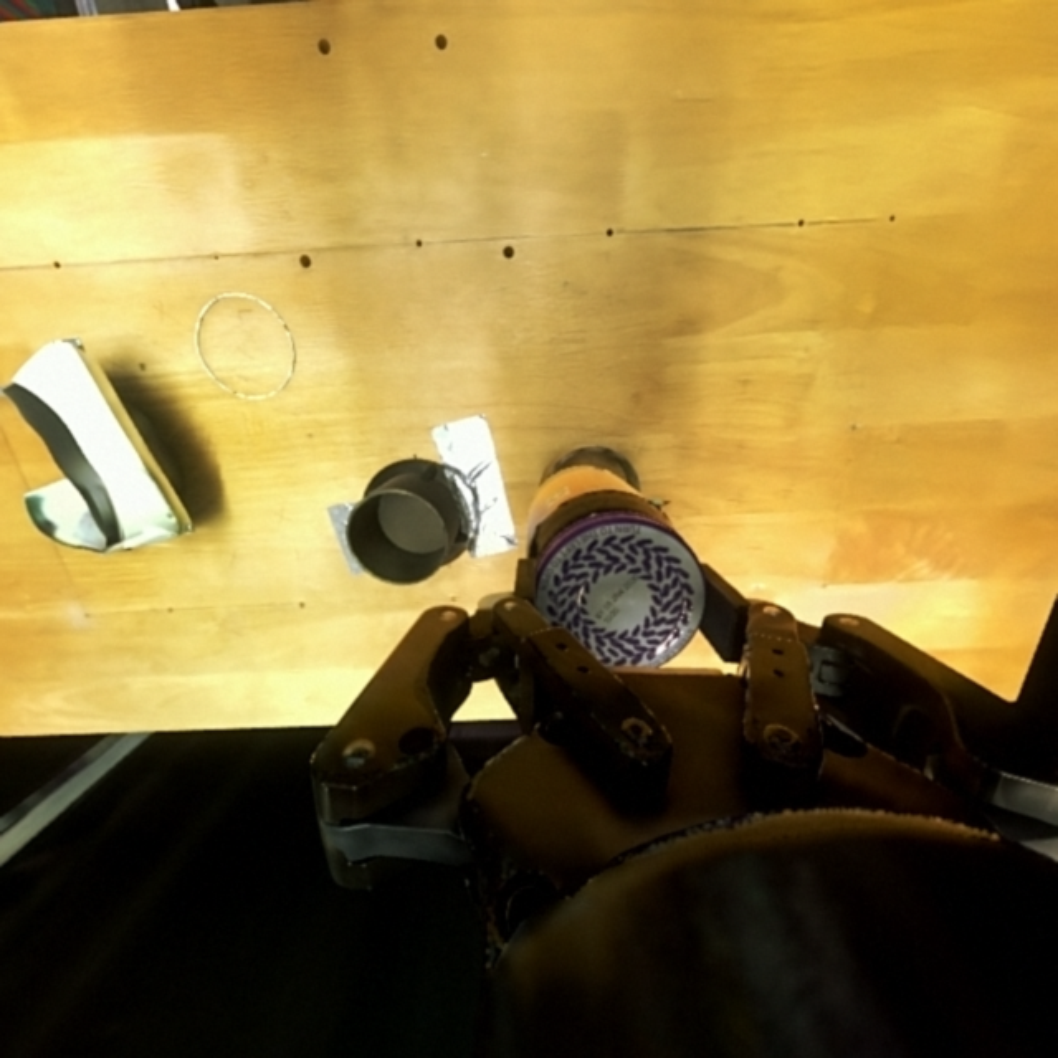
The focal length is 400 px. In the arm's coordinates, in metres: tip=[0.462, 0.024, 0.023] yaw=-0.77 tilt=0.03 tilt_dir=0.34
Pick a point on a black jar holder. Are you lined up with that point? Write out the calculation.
Black jar holder: pixel (400, 546)
Going straight down, the gripper lands at: (580, 513)
Gap right in the picture ≈ -0.156 m
Gap up in the picture ≈ -0.059 m
Picture right, in the arm's axes = (cos(yaw), sin(yaw)) = (cos(-0.77), sin(-0.77)) = (0.718, -0.696)
Picture up, in the arm's axes = (-sin(yaw), cos(yaw)) = (0.696, 0.718)
Move = gap right × picture right + gap up × picture up = -0.156 × (0.718, -0.696) + (-0.059) × (0.696, 0.718) = (-0.153, 0.066) m
Goal = tip + move = (0.462, 0.024) + (-0.153, 0.066) = (0.309, 0.090) m
Length of the move = √((-0.153)² + 0.066²) = 0.167 m
Lined up (within 0.02 m)? 0.167 ≥ 0.02, so no
